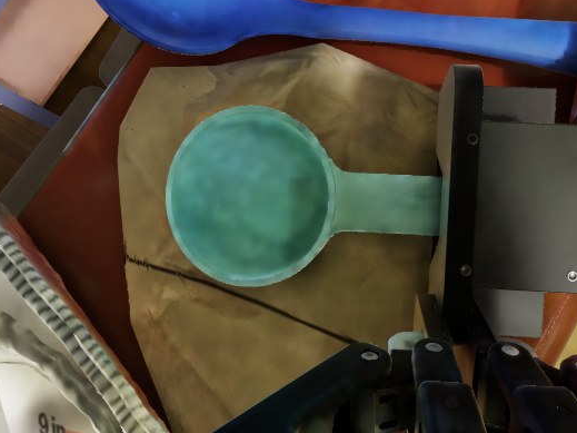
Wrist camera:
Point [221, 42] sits 22.1 cm from the camera.
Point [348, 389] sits 10.0 cm from the camera.
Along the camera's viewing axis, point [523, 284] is 12.7 cm out.
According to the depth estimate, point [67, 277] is 24.1 cm from the camera.
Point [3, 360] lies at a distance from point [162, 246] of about 9.1 cm.
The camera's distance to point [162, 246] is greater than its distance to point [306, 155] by 3.3 cm.
